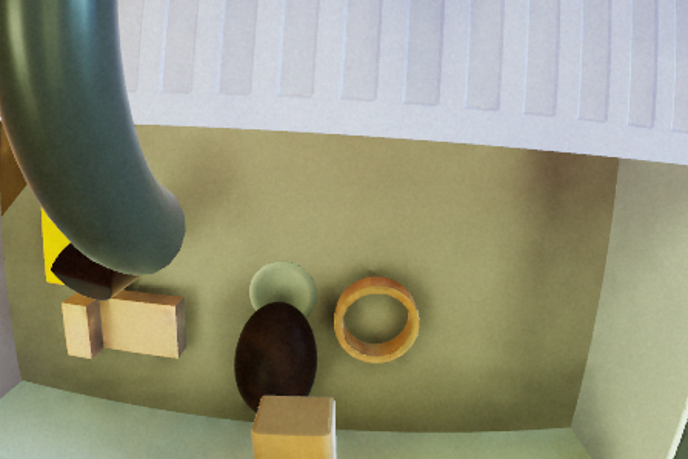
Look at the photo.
Quick one: is the wooden ring under 2 centimeters wide? No
What's the z-distance of the dark brown egg from the camera? In cm, please. A rough figure will do. Number only. 21
